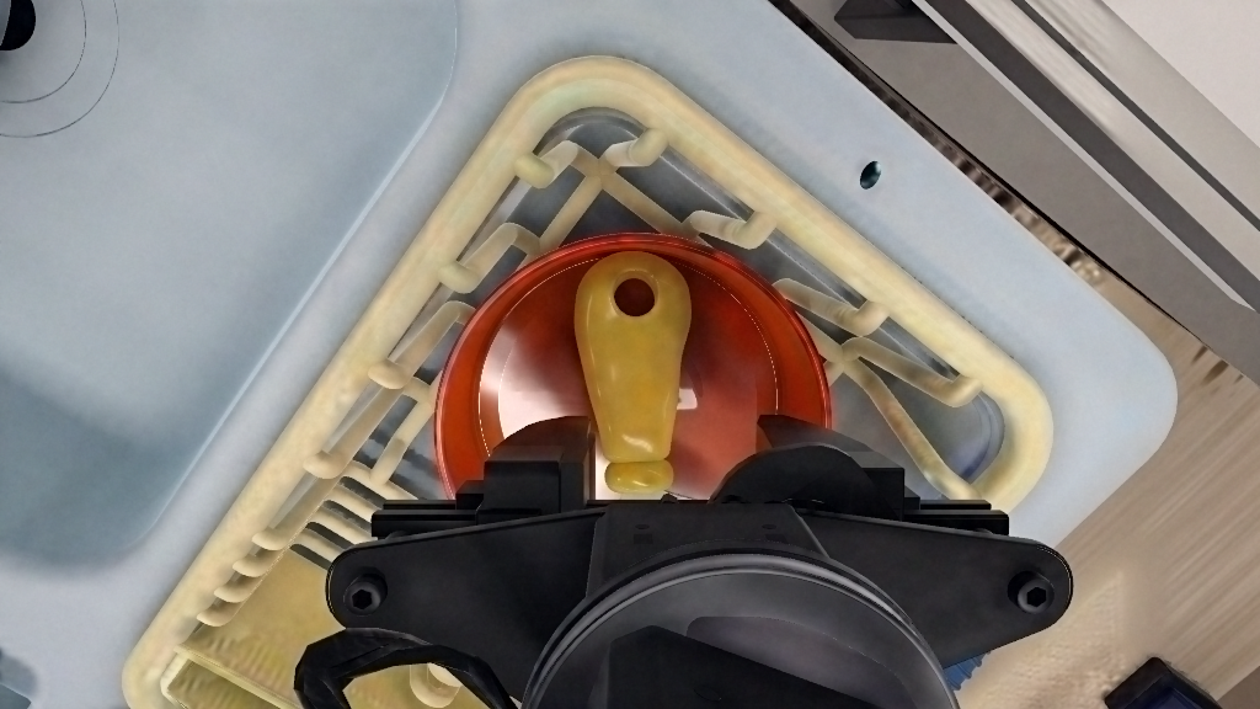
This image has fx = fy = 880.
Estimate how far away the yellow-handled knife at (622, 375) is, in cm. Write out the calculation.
Physical size ≈ 2.2 cm
Opposite edges: (584, 377), (680, 374)
Apparent size = √((680 − 584)² + (377 − 374)²) = 96 px
Distance = focal length × physical size ÷ apparent size = 880 × 2.2 ÷ 96 = 20.2 cm
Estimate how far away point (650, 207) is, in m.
0.214
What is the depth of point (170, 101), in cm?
21.9
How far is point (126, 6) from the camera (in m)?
0.211
